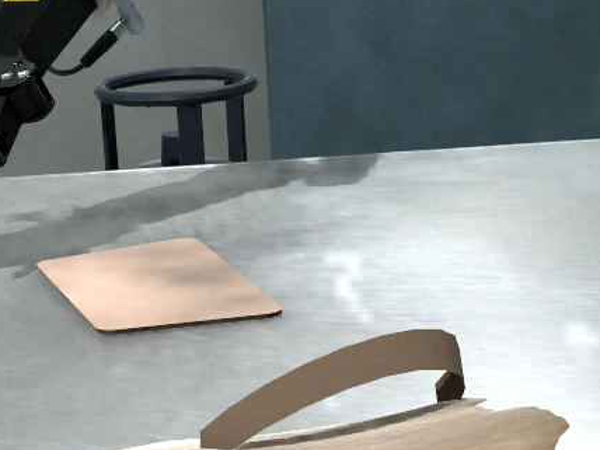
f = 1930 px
> What distance is the pinkish-brown scraper at [115, 306] from the camera at? Report lengths in cm. Digits only.
87.4
> What is the depth value of point [543, 289]? Report lengths in cm. Digits only.
87.7
> Depth estimate for point [267, 279], please. Report lengths in cm. Digits only.
91.7
> Along the viewing direction, how far away is point [35, 44]? Report lengths in cm. Digits only.
98.6
